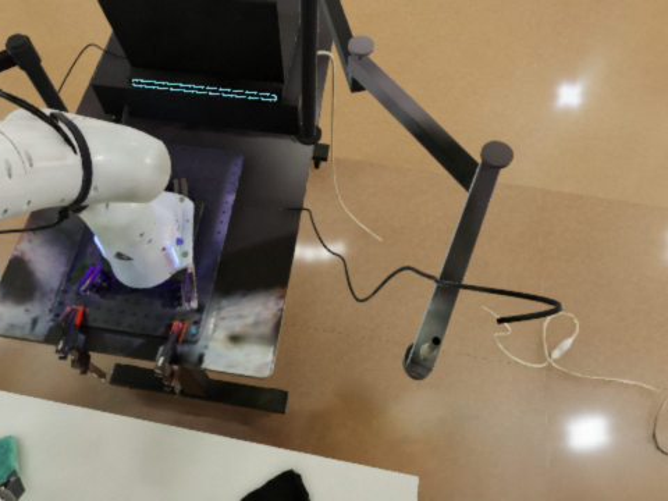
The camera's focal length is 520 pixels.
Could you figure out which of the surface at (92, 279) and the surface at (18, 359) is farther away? The surface at (18, 359).
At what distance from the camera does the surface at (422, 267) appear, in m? 2.05 m.
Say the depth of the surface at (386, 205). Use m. 2.16 m.
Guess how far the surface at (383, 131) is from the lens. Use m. 2.33 m.
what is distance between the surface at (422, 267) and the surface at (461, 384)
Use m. 0.45 m.
